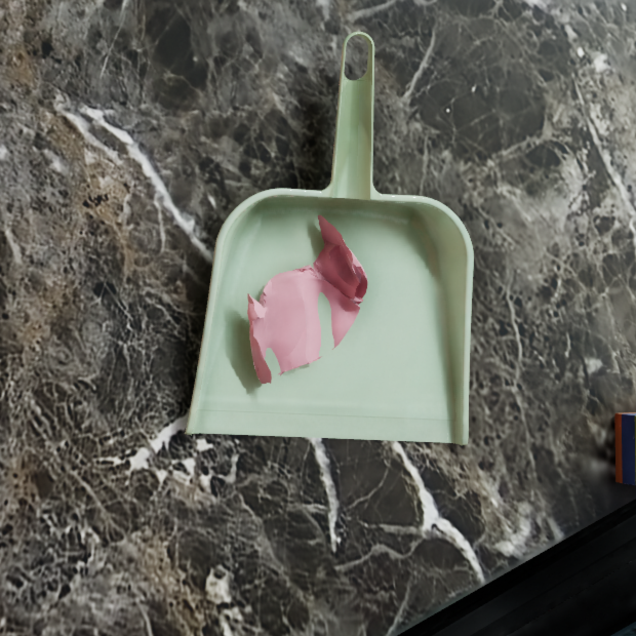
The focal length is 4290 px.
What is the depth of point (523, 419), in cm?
195.3
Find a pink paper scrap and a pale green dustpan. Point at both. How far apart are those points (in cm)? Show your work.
Pink paper scrap: at (289, 297), depth ≈ 191.4 cm
Pale green dustpan: at (421, 332), depth ≈ 193.6 cm
Gap in the image plane ≈ 6.0 cm
Depth gap = 193.6 − 191.4 = 2.2 cm
Distance = √(gap in the image plane² + depth gap²) = √(6.0² + 2.2²) = 6.4 cm
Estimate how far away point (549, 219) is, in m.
1.95
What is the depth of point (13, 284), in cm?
188.4
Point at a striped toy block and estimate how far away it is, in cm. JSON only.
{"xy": [628, 425], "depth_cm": 194.6}
